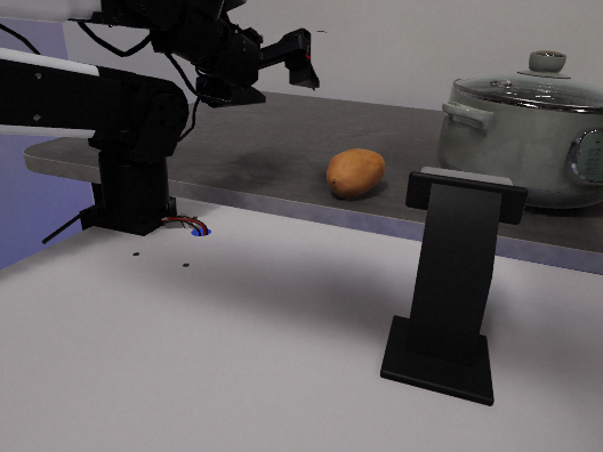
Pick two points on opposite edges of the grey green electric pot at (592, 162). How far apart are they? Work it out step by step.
Physical span ≈ 12.6 cm
Edges: (531, 206), (543, 106)
Span in the image = √((543 − 531)² + (206 − 106)²) = 101 px
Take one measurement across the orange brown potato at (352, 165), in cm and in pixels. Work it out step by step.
Physical span ≈ 5.9 cm
Edges: (345, 150), (365, 191)
Span in the image = √((365 − 345)² + (191 − 150)²) = 46 px
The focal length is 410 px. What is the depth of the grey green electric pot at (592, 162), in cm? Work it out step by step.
Distance from the camera = focal length × physical span ÷ span in the image = 410 × 12.6 ÷ 101 = 51.1 cm
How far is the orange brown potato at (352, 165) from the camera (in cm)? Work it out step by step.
Distance from the camera = focal length × physical span ÷ span in the image = 410 × 5.9 ÷ 46 = 52.6 cm
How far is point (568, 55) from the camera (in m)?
1.050
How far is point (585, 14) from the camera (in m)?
1.010
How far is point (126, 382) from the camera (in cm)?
23.3
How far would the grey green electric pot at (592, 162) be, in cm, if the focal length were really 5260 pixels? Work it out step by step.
Distance from the camera = focal length × physical span ÷ span in the image = 5260 × 12.6 ÷ 101 = 656.2 cm
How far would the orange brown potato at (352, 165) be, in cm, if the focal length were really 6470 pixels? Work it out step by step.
Distance from the camera = focal length × physical span ÷ span in the image = 6470 × 5.9 ÷ 46 = 829.8 cm
